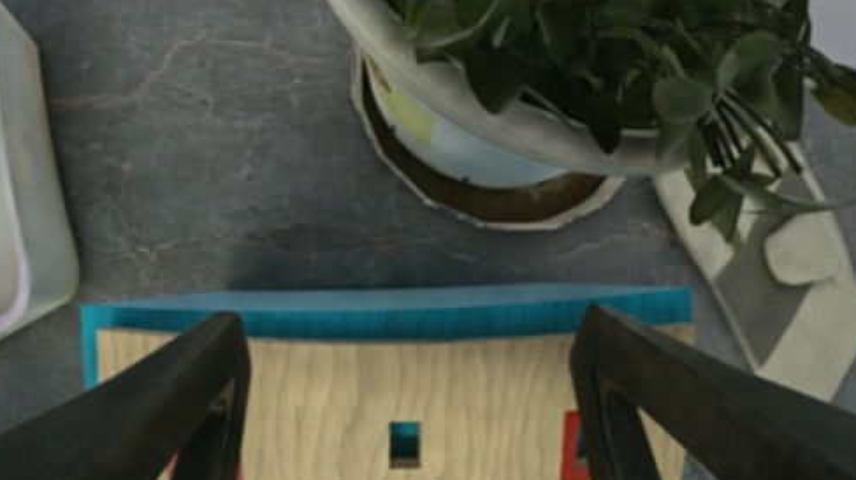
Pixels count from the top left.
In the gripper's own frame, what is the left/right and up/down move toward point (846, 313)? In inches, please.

13.2 in to the right and 4.4 in down.

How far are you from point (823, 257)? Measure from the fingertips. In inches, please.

13.0 in.

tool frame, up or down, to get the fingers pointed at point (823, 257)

Down.

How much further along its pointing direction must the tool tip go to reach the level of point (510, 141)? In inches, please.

1.5 in.

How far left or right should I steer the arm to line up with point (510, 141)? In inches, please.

0.9 in to the right.

